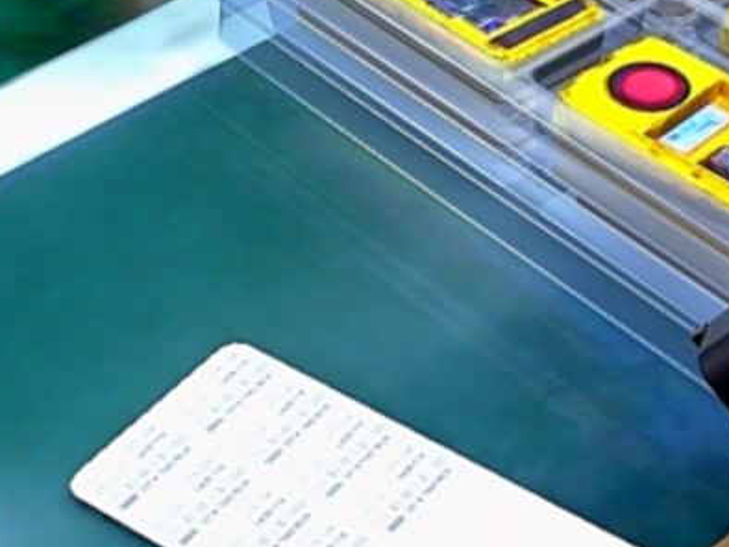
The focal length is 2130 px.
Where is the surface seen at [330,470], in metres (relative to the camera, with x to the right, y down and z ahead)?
(-0.012, 0.070, 0.758)

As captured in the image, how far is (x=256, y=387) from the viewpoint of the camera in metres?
0.790

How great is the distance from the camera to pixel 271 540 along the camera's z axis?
733 mm

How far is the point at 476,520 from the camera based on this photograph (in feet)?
2.431

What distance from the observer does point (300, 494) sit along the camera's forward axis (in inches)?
29.52

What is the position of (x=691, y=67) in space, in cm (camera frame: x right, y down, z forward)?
(12.9, -8.1, 84.1)

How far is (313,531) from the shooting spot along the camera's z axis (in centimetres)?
73.7

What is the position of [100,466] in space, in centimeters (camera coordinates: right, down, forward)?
(-9.4, 6.9, 75.9)

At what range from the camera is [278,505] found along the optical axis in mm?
746

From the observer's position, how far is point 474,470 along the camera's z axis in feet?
2.489

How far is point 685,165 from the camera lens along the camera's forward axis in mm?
794

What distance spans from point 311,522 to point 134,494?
0.209ft

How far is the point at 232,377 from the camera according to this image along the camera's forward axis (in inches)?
31.24
